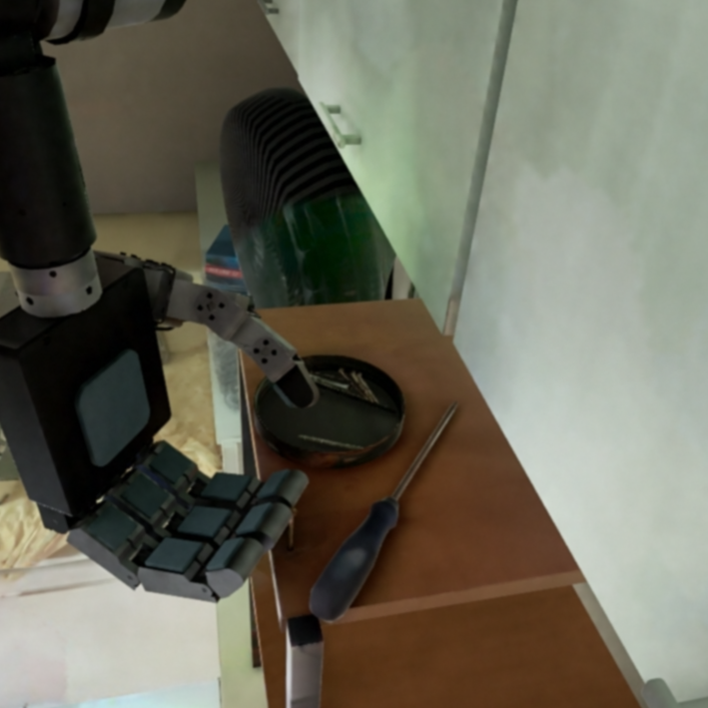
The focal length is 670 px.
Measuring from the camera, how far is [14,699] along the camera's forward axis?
1.633 meters

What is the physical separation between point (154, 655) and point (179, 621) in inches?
5.77

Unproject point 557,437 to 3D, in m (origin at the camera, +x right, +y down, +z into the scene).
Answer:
(0.094, 0.039, 0.309)

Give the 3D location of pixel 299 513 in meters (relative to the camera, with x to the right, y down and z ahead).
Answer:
(-0.038, 0.111, 0.466)

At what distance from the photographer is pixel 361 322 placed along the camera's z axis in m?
0.662

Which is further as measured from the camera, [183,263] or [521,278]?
[183,263]

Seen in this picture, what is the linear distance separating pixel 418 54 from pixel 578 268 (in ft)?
0.775

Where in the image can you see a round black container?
(340,416)

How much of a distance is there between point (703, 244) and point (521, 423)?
153 millimetres

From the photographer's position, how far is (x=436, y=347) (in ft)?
2.087

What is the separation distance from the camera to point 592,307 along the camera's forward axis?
0.273m

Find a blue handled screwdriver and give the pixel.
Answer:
[328, 608]

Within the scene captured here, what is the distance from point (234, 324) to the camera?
0.418m

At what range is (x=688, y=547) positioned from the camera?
0.228 m

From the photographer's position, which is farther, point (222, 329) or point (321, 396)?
point (321, 396)

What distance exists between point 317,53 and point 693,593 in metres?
0.706

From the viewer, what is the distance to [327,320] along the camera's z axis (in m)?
0.661

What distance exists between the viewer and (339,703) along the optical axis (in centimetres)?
68.2

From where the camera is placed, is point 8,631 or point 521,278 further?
point 8,631
